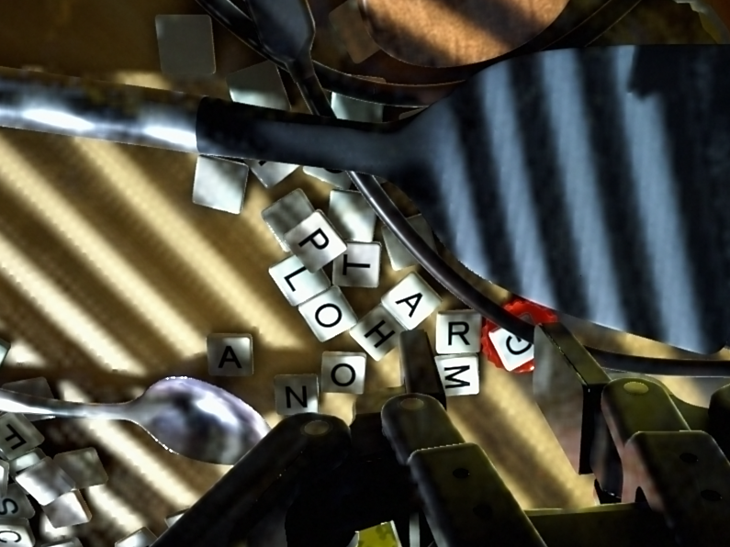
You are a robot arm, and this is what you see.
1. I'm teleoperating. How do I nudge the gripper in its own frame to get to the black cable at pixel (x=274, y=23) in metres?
Left by 0.055 m, up by 0.082 m, forward by 0.083 m.
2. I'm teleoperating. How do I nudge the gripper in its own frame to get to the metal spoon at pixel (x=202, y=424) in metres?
Left by 0.099 m, down by 0.078 m, forward by 0.105 m.
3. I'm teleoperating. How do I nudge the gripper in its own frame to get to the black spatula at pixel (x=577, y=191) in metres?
Right by 0.044 m, up by 0.030 m, forward by 0.068 m.
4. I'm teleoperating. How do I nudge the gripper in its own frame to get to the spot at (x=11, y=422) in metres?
Left by 0.179 m, down by 0.072 m, forward by 0.101 m.
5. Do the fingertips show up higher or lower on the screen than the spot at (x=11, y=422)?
Higher.
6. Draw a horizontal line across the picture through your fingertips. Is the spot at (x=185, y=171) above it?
Yes.
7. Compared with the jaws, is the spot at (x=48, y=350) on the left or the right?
Left.
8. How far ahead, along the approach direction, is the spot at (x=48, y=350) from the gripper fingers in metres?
0.109 m.
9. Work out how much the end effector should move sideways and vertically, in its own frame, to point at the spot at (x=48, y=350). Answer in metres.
Left by 0.160 m, down by 0.042 m.
